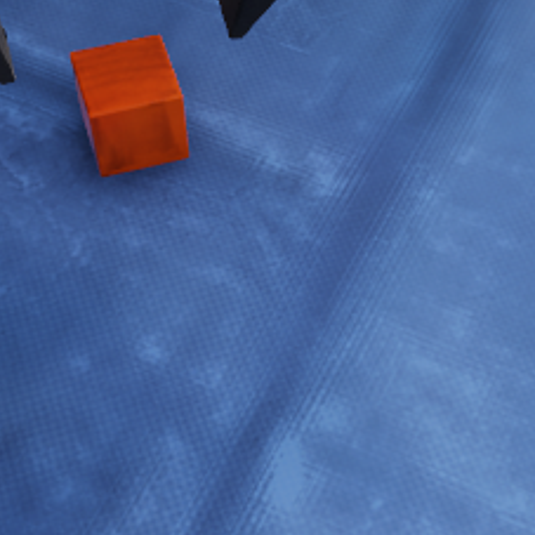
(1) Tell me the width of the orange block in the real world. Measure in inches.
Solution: 1.0
